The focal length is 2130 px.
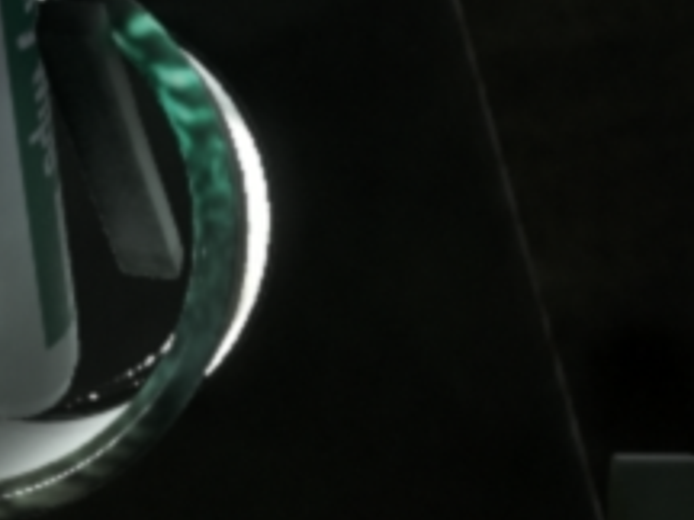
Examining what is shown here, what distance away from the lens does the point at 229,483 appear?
278 millimetres

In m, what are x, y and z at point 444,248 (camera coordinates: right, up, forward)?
(0.013, 0.001, 0.274)

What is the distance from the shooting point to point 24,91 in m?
0.22

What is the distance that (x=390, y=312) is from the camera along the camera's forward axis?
0.28 m

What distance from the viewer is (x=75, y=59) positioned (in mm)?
222

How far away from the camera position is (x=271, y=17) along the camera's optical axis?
27.6 centimetres

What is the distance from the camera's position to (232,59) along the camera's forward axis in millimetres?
276

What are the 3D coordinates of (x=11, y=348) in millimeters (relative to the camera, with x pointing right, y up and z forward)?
(-40, -10, 251)

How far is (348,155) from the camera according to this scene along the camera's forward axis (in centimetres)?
27.5

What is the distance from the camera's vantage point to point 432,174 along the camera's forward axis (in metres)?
0.27

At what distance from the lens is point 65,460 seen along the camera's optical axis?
0.746ft

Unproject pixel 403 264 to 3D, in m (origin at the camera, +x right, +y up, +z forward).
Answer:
(0.007, -0.001, 0.275)
